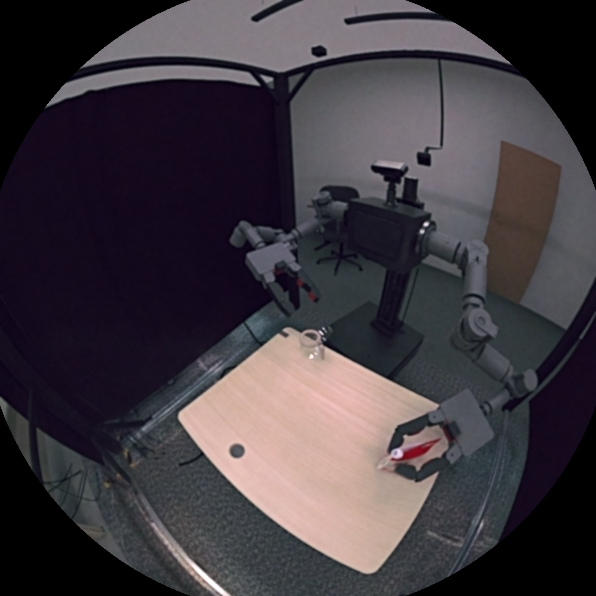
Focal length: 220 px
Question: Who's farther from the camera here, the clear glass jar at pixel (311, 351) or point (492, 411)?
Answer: clear glass jar at pixel (311, 351)

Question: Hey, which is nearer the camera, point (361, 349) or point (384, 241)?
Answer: point (384, 241)

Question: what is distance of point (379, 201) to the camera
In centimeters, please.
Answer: 86.8

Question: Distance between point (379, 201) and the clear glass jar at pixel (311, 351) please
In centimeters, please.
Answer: 71.3

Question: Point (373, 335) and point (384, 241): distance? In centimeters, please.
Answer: 70.0

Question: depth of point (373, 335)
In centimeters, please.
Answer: 131.7

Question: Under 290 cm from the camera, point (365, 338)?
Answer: yes

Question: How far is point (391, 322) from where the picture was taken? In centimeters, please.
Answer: 127.4

